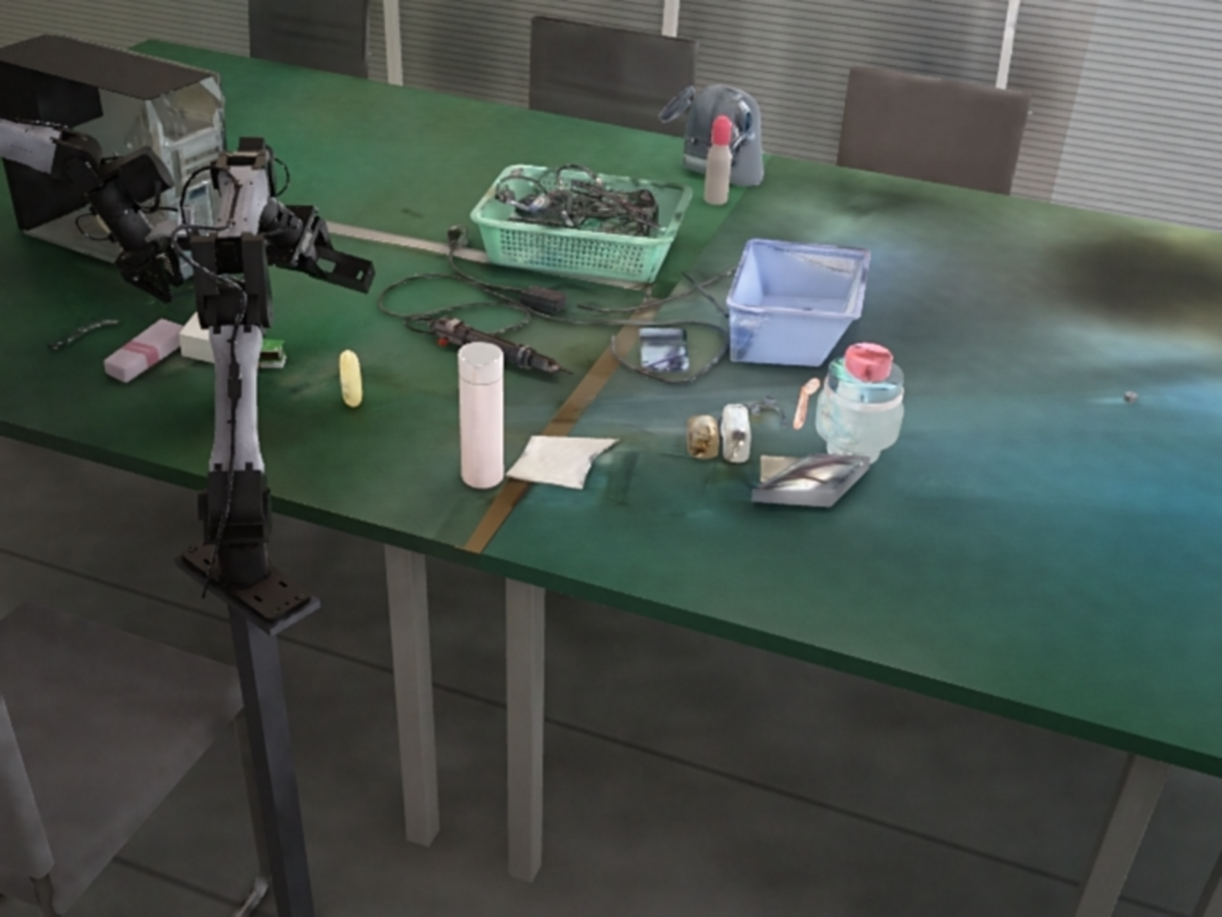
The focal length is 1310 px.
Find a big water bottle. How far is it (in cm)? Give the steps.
Location: (861, 414)
Opposite edges: (849, 455), (874, 345)
Size in the image = √((874 - 849)² + (455 - 345)²) = 113 px
Actual size ≈ 17.0 cm
Distance from the camera = focal length × actual size / size in the image = 1310 × 17.0 / 113 = 197.1 cm
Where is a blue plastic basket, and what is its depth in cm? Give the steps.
Location: (813, 298)
Opposite edges: (727, 298), (860, 309)
Size in the image = √((860 - 727)² + (309 - 298)²) = 133 px
Actual size ≈ 22.8 cm
Distance from the camera = focal length × actual size / size in the image = 1310 × 22.8 / 133 = 224.6 cm
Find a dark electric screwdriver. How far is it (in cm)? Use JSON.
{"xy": [451, 333], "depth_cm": 227.5}
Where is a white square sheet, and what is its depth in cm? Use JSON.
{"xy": [546, 451], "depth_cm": 202.9}
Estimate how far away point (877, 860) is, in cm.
235.3
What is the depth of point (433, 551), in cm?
185.4
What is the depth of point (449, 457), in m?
2.010
